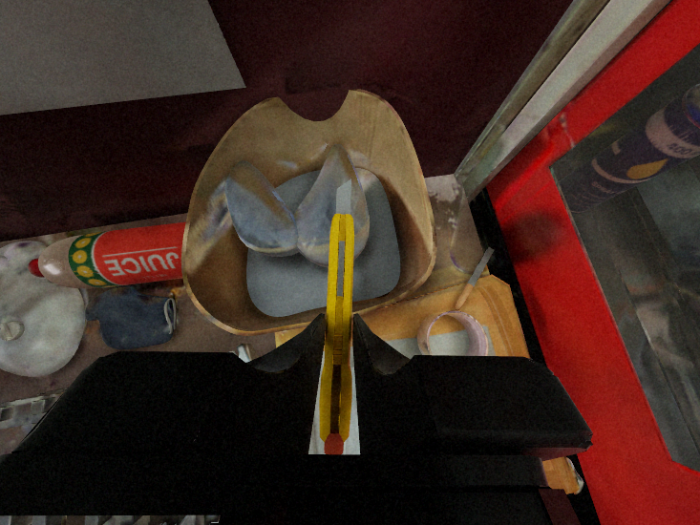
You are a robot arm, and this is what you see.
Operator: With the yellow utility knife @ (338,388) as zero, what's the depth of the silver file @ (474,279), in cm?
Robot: about 25.0 cm
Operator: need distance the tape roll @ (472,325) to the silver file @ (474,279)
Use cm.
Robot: about 8.5 cm
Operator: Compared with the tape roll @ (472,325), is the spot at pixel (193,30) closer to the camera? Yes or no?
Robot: yes
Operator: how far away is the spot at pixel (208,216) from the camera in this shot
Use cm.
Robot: about 25.1 cm
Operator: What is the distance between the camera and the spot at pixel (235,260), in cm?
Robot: about 30.5 cm
